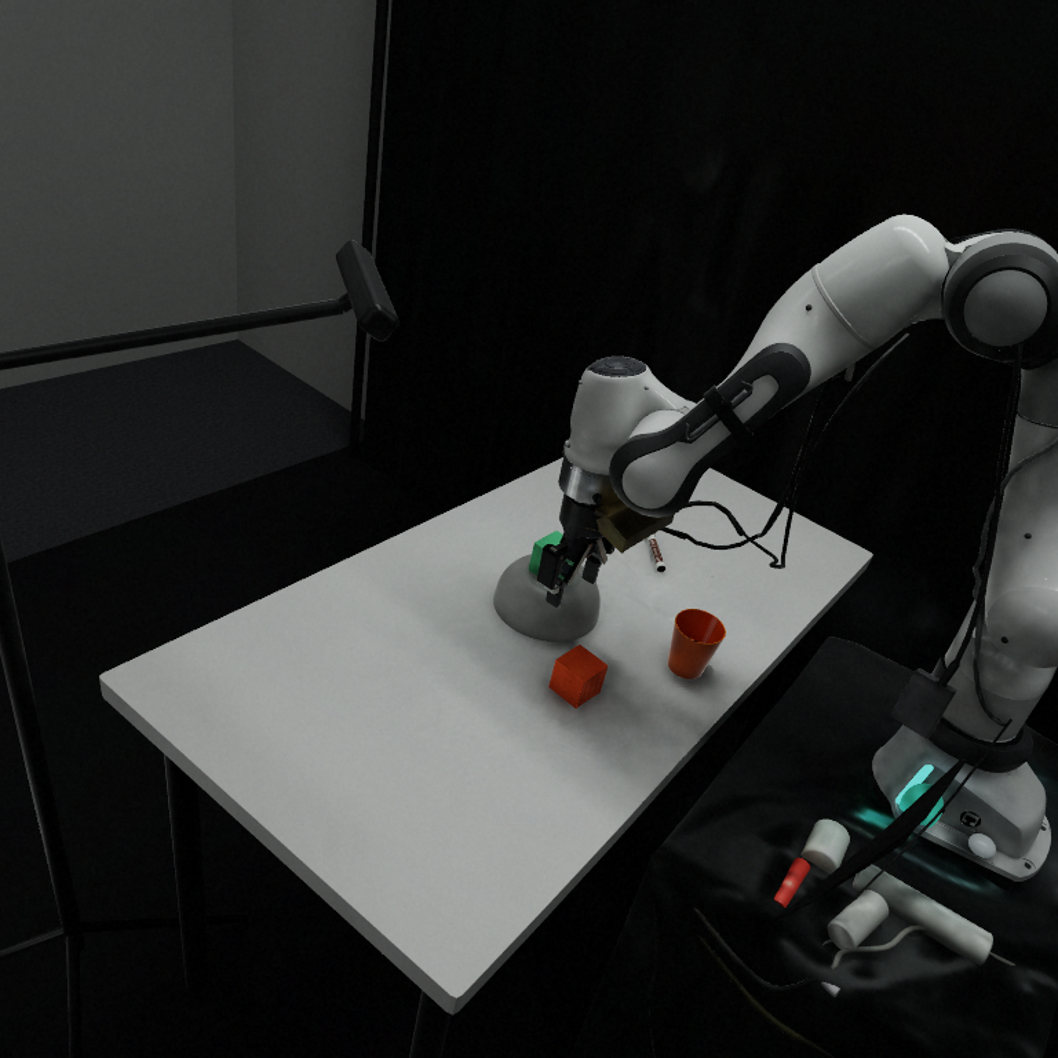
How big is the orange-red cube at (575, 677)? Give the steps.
Real span ≈ 7.5 cm
Opposite edges: (561, 696), (595, 654)
Span in the image = √((595 − 561)² + (696 − 654)²) = 54 px
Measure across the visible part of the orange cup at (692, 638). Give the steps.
Real span ≈ 10.5 cm
Opposite edges: (672, 671), (709, 613)
Span in the image = √((709 − 672)² + (671 − 613)²) = 69 px
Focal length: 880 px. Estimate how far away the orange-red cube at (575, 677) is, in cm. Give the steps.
Distance from the camera = focal length × real span ÷ span in the image = 880 × 7.5 ÷ 54 = 122.2 cm
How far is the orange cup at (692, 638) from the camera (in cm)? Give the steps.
Distance from the camera = focal length × real span ÷ span in the image = 880 × 10.5 ÷ 69 = 133.9 cm
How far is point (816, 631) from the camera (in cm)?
213.8
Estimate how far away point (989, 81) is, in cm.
152.5
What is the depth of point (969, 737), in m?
1.03
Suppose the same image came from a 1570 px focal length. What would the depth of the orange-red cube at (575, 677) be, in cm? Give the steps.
Distance from the camera = focal length × real span ÷ span in the image = 1570 × 7.5 ÷ 54 = 218.1 cm
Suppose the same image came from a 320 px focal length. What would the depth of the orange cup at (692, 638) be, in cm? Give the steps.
Distance from the camera = focal length × real span ÷ span in the image = 320 × 10.5 ÷ 69 = 48.7 cm
